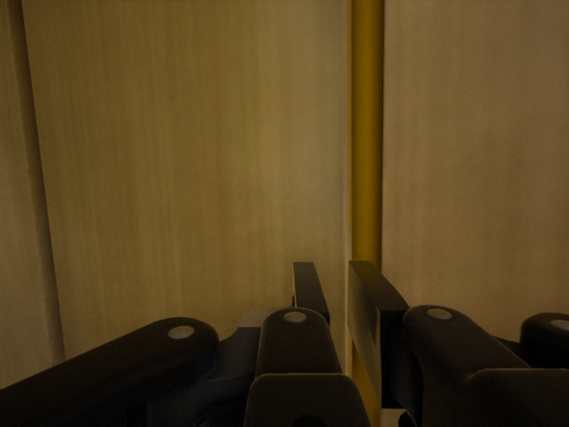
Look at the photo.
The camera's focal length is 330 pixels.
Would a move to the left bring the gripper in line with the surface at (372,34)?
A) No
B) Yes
A
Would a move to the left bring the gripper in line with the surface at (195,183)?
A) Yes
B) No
A
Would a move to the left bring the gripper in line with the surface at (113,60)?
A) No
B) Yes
B
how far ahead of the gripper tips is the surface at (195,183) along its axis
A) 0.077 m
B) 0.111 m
A
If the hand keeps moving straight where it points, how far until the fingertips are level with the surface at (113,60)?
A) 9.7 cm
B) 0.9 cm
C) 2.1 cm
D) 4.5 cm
A
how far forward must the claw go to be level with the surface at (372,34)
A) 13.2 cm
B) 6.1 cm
B
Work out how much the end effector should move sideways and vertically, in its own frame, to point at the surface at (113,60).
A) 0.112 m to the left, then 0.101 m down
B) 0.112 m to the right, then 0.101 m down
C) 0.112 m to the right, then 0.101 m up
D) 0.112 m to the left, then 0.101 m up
D
